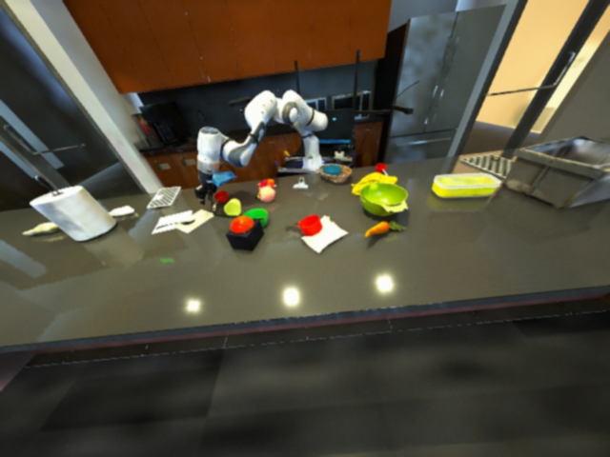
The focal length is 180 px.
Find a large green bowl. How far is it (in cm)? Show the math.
Pixel: (385, 195)
Edge pixels: (360, 198), (406, 198)
Span in the image = 406 - 360 = 46 px
Physical span ≈ 19.6 cm
Distance from the camera = focal length * physical span / span in the image = 180 * 19.6 / 46 = 76.7 cm
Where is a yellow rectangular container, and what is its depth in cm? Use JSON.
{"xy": [466, 182], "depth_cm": 86.6}
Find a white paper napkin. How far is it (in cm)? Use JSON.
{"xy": [314, 241], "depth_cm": 68.3}
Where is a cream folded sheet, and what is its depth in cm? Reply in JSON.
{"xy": [207, 215], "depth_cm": 93.3}
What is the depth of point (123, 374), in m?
1.210
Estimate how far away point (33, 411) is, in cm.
110.7
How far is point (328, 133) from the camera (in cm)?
180.2
